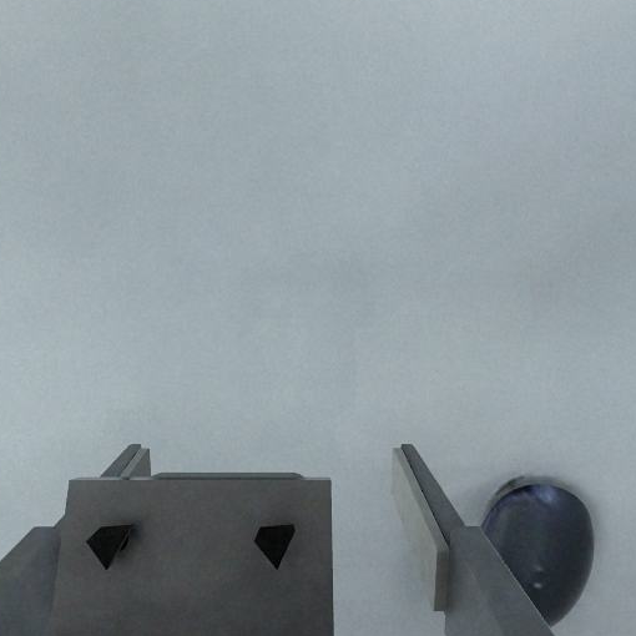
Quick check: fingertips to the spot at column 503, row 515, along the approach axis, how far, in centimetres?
about 8.4cm
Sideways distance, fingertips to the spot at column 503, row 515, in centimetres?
12.9cm to the right
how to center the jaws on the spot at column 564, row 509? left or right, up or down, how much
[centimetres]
16.3cm to the right, 7.5cm down
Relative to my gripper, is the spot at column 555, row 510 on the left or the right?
right
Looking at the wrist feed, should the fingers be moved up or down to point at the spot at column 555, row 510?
down
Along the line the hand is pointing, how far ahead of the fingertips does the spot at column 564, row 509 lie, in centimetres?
about 8.2cm
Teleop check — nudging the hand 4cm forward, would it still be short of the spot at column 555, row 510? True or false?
true
